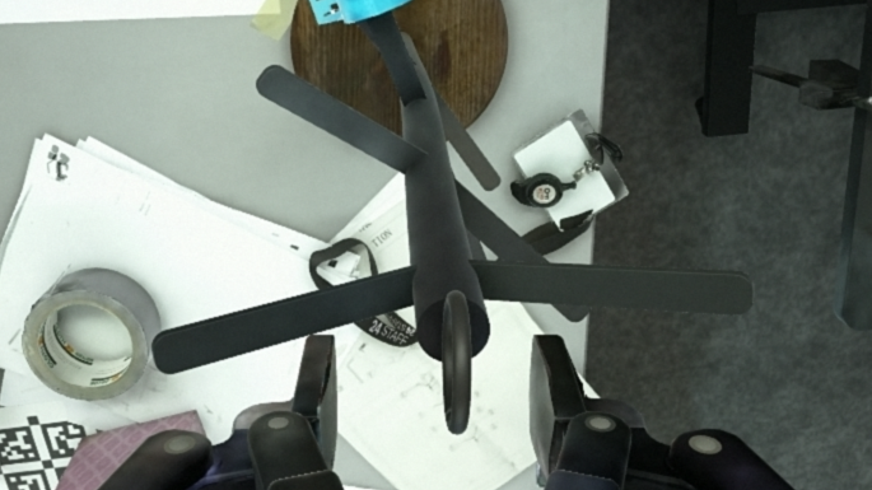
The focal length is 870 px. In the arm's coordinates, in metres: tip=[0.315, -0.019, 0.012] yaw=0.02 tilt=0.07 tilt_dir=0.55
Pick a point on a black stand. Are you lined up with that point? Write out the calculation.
Black stand: at (411, 93)
Spot straight below the gripper: (433, 344)
Gap right in the image ≈ 0.007 m, after correcting for the viewing angle (in raw pixels, the point is left of the landing spot)
Gap up in the image ≈ 0.024 m
Image right, in the arm's axes = (cos(yaw), sin(yaw)) = (cos(0.02), sin(0.02)) = (1.000, 0.020)
Image up, in the arm's axes = (-sin(yaw), cos(yaw)) = (-0.020, 1.000)
Move = gap right × image right + gap up × image up = 0.007 × (1.000, 0.020) + 0.024 × (-0.020, 1.000) = (0.007, 0.024) m
Target = tip + move = (0.315, -0.019) + (0.007, 0.024) = (0.322, 0.005) m
Distance to move = √(0.007² + 0.024²) = 0.025 m
Lined up (within 0.02 m)? 0.025 ≥ 0.02, so no
